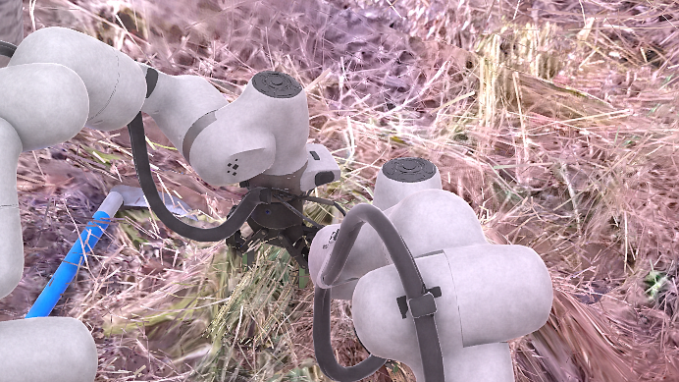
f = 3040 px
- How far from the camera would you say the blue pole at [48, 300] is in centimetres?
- From where the picture was taken, the blue pole at [48, 300] is about 433 cm away.
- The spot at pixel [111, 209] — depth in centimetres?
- From where the picture was taken, the spot at pixel [111, 209] is about 449 cm away.
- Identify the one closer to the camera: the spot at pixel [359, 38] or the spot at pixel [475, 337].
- Between the spot at pixel [359, 38] and the spot at pixel [475, 337], the one that comes first in depth is the spot at pixel [475, 337].
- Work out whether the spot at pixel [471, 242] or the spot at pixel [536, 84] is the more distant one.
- Comparing the spot at pixel [471, 242] with the spot at pixel [536, 84], the object at greater depth is the spot at pixel [536, 84].
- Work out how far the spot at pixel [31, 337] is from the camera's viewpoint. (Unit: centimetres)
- Relative to the camera, the spot at pixel [31, 337] sits at a depth of 373 cm.
